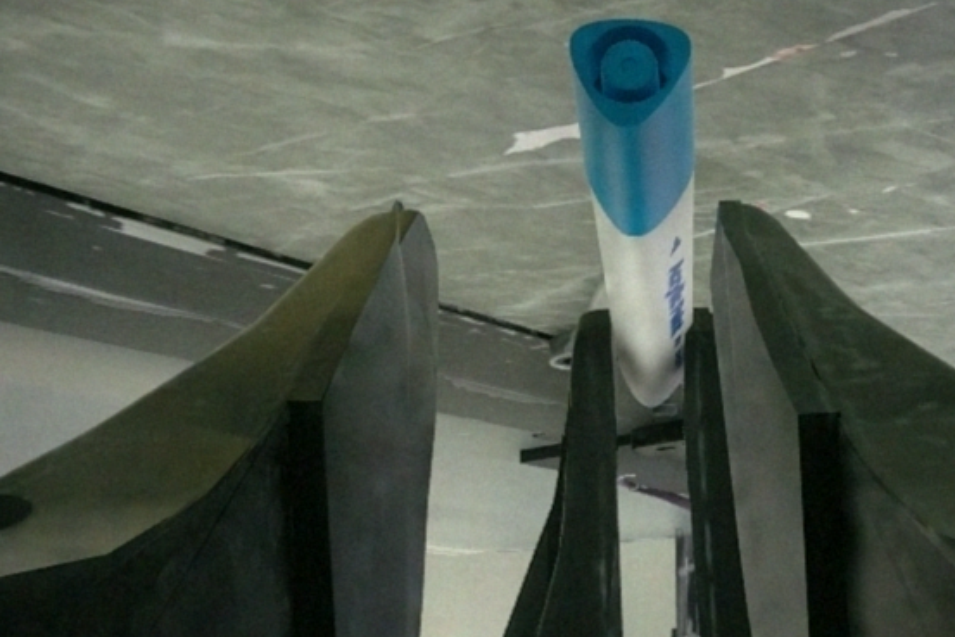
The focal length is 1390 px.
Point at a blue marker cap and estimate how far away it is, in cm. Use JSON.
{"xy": [641, 144], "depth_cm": 13.9}
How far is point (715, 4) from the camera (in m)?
0.273
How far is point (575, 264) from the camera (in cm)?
42.6
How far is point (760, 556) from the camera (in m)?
0.119
